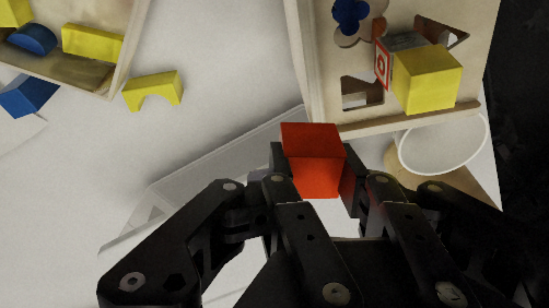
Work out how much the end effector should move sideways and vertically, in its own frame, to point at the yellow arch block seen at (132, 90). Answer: To line the gripper up with the yellow arch block seen at (132, 90) in its own frame, it should move 6.4 in left and 0.4 in down.
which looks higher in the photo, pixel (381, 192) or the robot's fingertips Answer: In the photo, the robot's fingertips appear higher than pixel (381, 192).
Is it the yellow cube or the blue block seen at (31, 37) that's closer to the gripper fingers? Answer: Go with the yellow cube.
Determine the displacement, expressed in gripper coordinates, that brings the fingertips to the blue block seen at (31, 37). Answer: Using the gripper's own axes, the move from the fingertips to the blue block seen at (31, 37) is 9.7 in left, 1.9 in up and 7.1 in forward.
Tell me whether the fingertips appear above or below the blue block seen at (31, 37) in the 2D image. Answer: In the 2D image, the fingertips are below the blue block seen at (31, 37).
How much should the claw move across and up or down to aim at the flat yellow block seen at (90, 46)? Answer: 7.8 in left and 1.5 in up should do it.
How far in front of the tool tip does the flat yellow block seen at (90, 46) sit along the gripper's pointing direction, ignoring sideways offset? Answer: Looks like 7.8 in.
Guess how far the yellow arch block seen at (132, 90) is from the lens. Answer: About 14.1 in from the camera.
